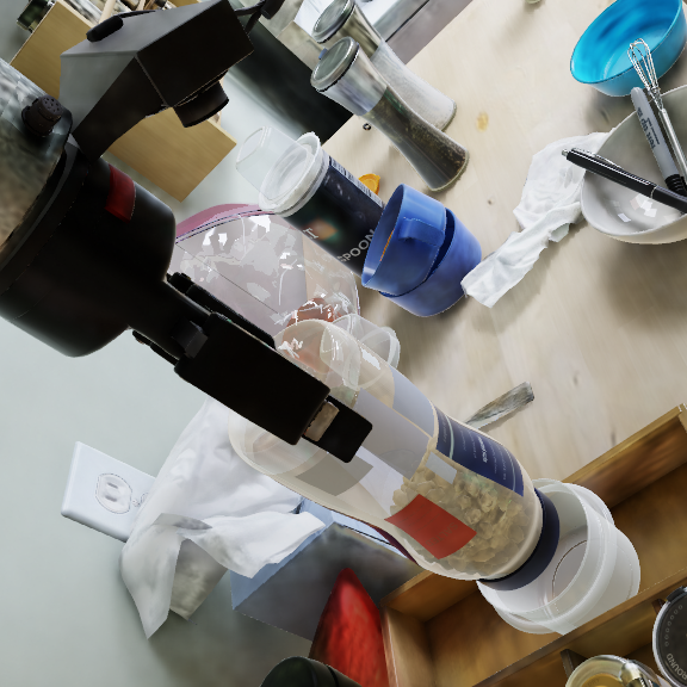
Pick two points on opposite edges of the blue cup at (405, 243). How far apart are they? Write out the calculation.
Real size ≈ 9.9 cm
Opposite edges: (385, 292), (426, 195)
Size in pixels = √((426 - 385)² + (292 - 195)²) = 105 px
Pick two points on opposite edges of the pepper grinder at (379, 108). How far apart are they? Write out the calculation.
Real size ≈ 19.8 cm
Opposite edges: (324, 54), (455, 182)
Size in pixels = √((455 - 324)² + (182 - 54)²) = 183 px
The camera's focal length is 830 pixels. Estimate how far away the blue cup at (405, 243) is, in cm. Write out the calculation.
Depth = focal length × real size / size in pixels = 830 × 9.9 / 105 = 78.3 cm
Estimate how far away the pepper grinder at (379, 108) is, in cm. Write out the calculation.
Depth = focal length × real size / size in pixels = 830 × 19.8 / 183 = 89.8 cm
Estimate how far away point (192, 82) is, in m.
0.281
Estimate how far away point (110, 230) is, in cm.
30.6
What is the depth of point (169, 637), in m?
0.588
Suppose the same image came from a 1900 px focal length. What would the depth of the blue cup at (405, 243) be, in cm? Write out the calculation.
Depth = focal length × real size / size in pixels = 1900 × 9.9 / 105 = 179.1 cm
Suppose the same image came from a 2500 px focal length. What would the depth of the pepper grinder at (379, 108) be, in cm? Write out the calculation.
Depth = focal length × real size / size in pixels = 2500 × 19.8 / 183 = 270.5 cm
